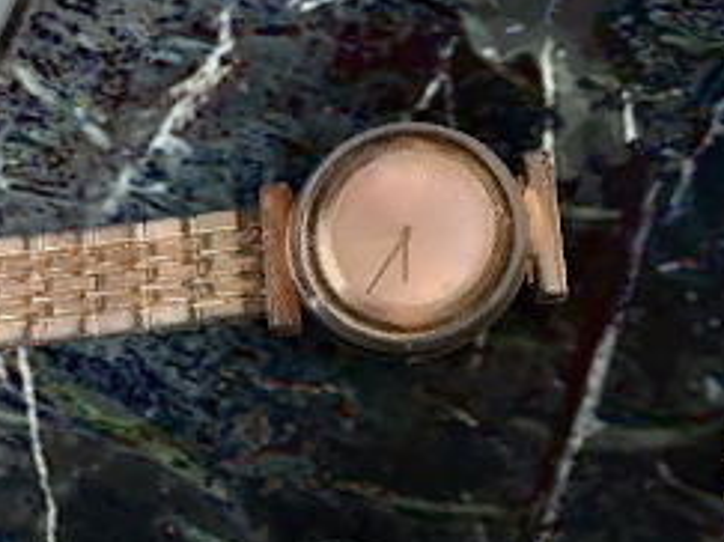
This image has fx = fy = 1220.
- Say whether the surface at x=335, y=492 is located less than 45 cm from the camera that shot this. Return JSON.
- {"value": true}
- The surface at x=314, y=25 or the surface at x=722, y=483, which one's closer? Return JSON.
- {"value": "surface at x=722, y=483"}
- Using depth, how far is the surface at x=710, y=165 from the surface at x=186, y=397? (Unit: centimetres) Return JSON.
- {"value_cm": 10.1}
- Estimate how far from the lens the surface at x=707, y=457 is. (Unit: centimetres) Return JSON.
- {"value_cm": 19.9}
